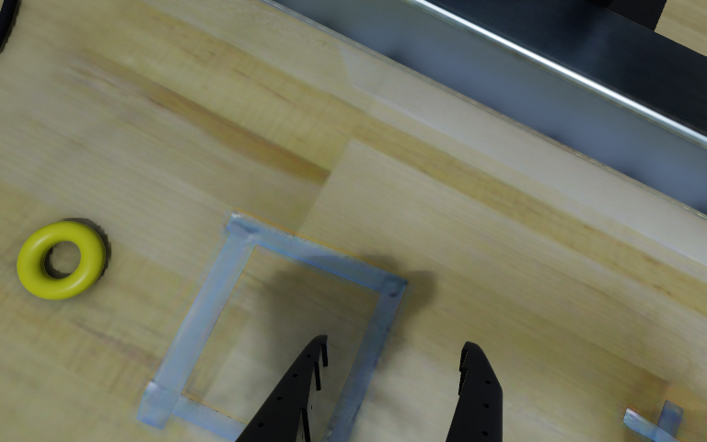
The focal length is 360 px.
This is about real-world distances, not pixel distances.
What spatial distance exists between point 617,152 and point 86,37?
32.3cm

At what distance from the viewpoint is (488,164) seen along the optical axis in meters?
0.22

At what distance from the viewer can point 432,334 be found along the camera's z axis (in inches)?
7.71

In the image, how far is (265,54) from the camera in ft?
0.74

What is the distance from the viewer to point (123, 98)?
21.2 centimetres

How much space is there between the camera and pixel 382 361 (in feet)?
0.63

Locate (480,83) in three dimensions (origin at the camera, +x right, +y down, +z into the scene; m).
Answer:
(0.074, -0.081, 0.212)

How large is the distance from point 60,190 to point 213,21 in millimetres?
134

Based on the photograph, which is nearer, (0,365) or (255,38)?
(0,365)

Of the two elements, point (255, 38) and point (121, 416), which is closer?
point (121, 416)

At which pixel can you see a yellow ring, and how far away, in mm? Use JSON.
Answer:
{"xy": [89, 255], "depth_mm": 181}

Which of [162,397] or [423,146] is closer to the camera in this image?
[162,397]

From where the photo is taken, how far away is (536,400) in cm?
19.2

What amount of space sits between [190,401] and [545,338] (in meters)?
0.19

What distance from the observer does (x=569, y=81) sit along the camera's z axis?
0.18 m

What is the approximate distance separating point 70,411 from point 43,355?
0.03 meters

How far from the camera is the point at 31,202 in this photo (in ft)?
0.64

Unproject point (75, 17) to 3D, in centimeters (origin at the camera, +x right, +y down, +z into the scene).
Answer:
(-17.0, -12.5, 22.1)
